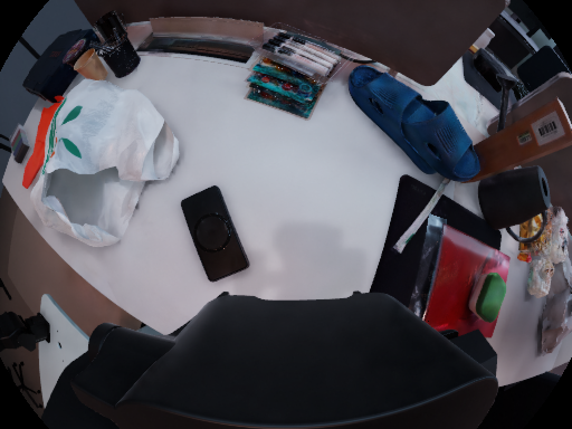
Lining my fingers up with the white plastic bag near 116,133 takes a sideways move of 30.5 cm left.
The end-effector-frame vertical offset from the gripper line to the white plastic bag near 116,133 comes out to 14.0 cm up.
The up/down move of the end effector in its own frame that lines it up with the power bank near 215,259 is 6.9 cm down.
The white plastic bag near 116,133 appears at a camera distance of 29.2 cm.
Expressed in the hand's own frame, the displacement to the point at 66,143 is 35.4 cm left, 13.9 cm up and 12.1 cm forward.
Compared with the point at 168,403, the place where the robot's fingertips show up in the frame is higher.
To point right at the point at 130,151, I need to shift 27.2 cm left and 10.4 cm up.
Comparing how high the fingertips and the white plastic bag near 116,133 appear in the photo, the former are lower.
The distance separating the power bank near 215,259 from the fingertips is 20.6 cm.
